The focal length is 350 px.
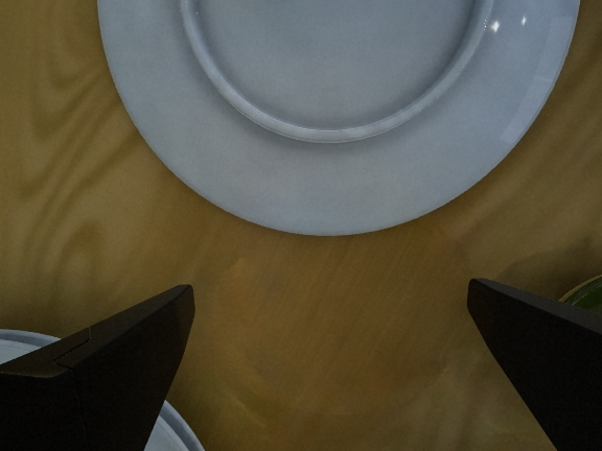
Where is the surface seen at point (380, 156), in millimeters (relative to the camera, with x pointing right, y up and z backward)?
(33, 30, -146)

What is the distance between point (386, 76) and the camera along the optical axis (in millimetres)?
135

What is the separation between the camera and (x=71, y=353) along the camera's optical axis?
0.207 feet

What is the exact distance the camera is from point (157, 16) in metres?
0.134

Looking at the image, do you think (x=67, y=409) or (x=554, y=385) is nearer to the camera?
(x=67, y=409)

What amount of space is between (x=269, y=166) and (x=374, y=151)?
4.5 cm

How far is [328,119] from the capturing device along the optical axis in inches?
5.49

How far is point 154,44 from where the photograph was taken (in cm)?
13.8

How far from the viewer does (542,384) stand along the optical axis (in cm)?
8.3

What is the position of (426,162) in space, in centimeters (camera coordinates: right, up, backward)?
(5.3, 2.8, -14.9)

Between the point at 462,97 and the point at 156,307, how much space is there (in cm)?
13.5

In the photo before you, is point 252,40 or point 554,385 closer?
point 554,385

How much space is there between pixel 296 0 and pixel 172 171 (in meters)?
0.091

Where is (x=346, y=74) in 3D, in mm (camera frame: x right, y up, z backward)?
(18, 60, -134)

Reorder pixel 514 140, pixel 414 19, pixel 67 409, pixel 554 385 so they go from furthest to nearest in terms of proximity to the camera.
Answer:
pixel 514 140 > pixel 414 19 > pixel 554 385 > pixel 67 409

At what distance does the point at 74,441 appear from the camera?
59mm

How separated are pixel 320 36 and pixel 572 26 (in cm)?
10.6

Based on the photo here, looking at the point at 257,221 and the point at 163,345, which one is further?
the point at 257,221

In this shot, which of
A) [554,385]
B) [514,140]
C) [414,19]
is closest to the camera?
[554,385]

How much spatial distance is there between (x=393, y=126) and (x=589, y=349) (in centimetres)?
9.1

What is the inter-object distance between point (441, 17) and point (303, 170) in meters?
0.079

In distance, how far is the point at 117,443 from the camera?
70 millimetres

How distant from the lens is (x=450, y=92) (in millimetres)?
138
